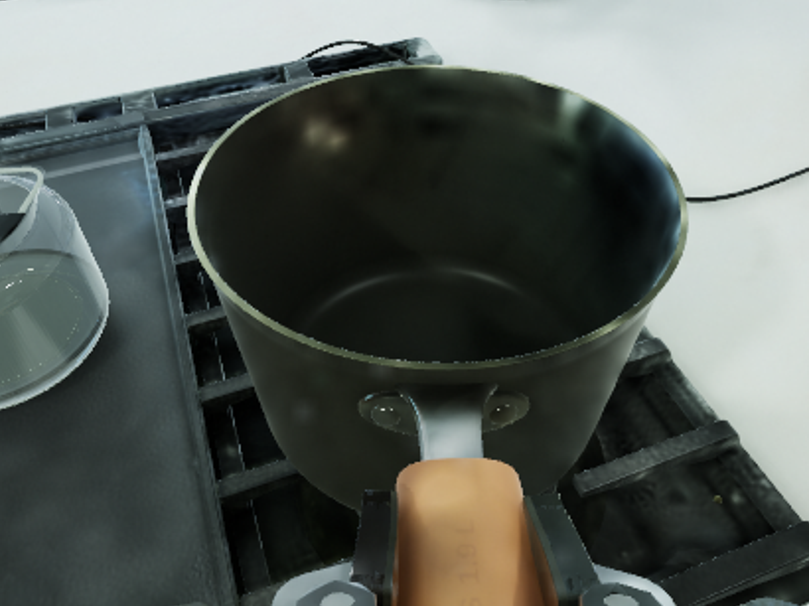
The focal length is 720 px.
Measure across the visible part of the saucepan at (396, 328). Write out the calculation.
Actual span ≈ 18.9 cm
Edges: (335, 499), (491, 69)
Span in pixels = √((491 − 335)² + (499 − 69)²) = 457 px
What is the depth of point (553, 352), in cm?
19.5
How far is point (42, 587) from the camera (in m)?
0.321
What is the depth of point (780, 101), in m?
0.641
